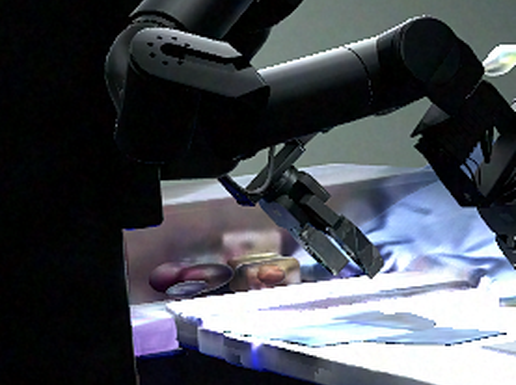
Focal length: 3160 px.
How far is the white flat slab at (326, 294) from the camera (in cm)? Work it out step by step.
Actual span ≈ 38.8 cm
Edges: (175, 316), (454, 277)
Span in pixels = √((454 − 175)² + (316 − 277)²) = 282 px
Depth = focal length × actual span / span in pixels = 3160 × 38.8 / 282 = 434.8 cm
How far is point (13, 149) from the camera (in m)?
3.38
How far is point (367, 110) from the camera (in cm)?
312.4
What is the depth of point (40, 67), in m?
3.38
